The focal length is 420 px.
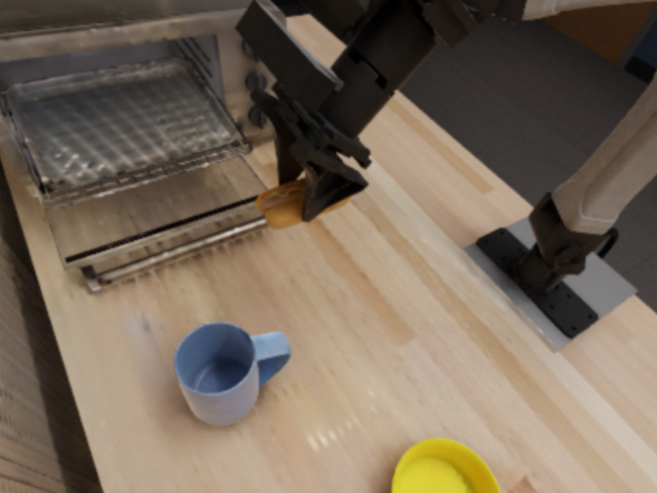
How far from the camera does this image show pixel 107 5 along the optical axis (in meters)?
0.573

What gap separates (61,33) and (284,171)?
0.330 meters

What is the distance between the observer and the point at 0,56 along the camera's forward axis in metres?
0.498

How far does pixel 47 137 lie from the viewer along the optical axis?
1.841 ft

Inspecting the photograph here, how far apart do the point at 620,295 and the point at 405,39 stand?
0.551 metres

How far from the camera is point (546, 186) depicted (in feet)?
6.739

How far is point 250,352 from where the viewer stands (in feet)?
1.500

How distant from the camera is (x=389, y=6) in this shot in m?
0.329

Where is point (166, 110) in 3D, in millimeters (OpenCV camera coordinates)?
(-236, -198, 625)

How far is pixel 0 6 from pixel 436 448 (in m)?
0.736

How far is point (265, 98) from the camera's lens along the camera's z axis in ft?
1.207

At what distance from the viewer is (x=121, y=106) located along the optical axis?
0.614 m

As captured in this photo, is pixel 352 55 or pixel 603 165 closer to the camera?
pixel 352 55

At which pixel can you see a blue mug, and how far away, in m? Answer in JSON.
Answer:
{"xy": [211, 360], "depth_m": 0.494}

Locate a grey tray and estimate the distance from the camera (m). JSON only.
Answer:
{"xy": [107, 104], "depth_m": 0.611}

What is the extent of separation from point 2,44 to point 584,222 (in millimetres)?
701

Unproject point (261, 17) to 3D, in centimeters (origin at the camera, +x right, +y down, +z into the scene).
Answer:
(-4.8, -16.4, 30.7)

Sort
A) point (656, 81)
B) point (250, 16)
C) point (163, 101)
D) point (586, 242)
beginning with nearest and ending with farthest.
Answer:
point (250, 16) → point (656, 81) → point (586, 242) → point (163, 101)

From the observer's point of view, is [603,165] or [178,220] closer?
[603,165]
